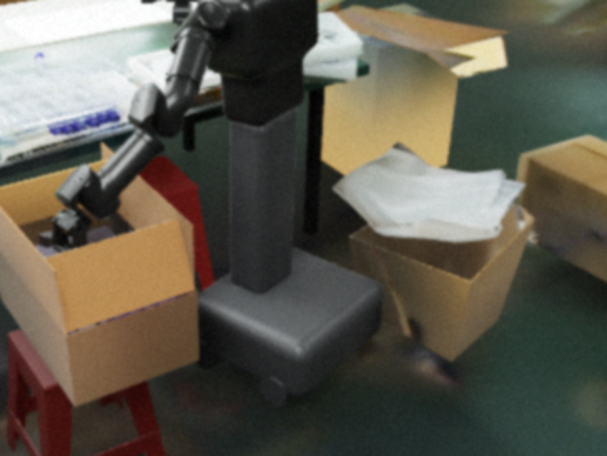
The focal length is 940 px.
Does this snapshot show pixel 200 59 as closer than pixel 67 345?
No

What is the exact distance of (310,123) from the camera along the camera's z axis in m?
3.506

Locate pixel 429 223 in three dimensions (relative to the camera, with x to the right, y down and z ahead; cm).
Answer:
(42.0, -1.3, 318.3)

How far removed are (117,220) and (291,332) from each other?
2.007ft

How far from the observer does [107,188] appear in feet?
7.115

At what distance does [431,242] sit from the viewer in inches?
140.26

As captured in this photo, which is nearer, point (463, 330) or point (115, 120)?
point (115, 120)

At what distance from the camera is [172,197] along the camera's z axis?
3149mm

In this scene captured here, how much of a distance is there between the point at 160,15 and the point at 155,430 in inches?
67.41

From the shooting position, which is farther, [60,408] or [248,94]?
[248,94]

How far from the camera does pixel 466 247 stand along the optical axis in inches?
134.27

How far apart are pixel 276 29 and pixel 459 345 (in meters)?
1.205

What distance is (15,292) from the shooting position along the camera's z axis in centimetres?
241.7

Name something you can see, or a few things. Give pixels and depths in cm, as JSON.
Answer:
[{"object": "brown cardboard box", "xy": [77, 295], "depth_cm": 212.6}, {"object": "white packaging", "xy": [333, 75], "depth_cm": 307.0}, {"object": "red stool", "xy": [52, 421], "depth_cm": 233.0}, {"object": "white plastic bag", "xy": [476, 208], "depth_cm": 322.3}]

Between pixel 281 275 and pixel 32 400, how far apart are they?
0.862 m

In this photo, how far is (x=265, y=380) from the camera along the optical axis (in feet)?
9.318

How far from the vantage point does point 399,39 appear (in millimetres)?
3576

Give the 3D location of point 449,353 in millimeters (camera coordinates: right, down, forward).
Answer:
(470, 405, 3071)
